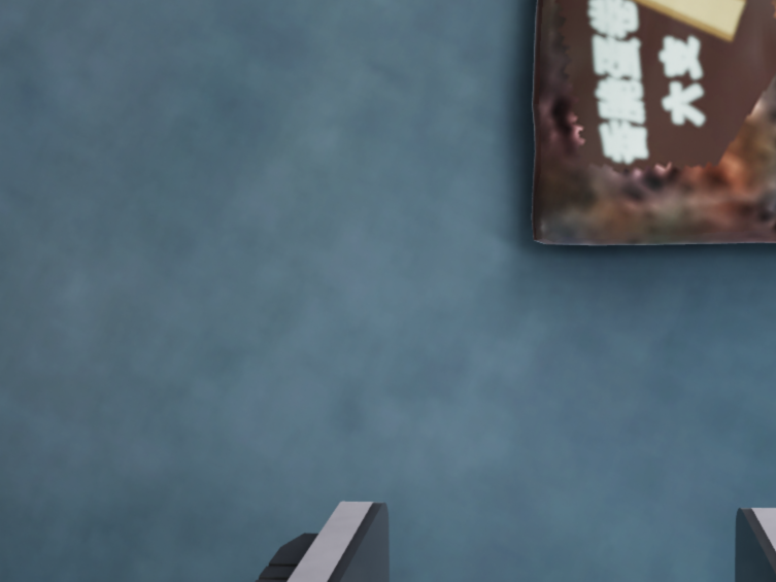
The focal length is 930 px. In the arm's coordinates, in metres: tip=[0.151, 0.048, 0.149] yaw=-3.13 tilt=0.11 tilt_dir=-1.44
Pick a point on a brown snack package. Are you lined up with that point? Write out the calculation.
Brown snack package: pixel (757, 13)
Spot straight below the gripper: (565, 467)
Offset right in the image ~ 0.041 m
Offset up in the image ~ 0.100 m
Image right, in the arm's axes = (cos(yaw), sin(yaw)) = (cos(-3.13), sin(-3.13)) = (-1.000, -0.012)
Image up, in the arm's axes = (-sin(yaw), cos(yaw)) = (0.012, -1.000)
Move = offset right * image right + offset up * image up = 0.041 * (-1.000, -0.012) + 0.100 * (0.012, -1.000) = (-0.040, -0.100) m
New position = tip + move = (0.151, 0.048) + (-0.040, -0.100) = (0.111, -0.052) m
Length of the move = sqrt((-0.040)**2 + (-0.100)**2) = 0.108 m
Lined up (within 0.02 m)? 0.108 >= 0.02, so no
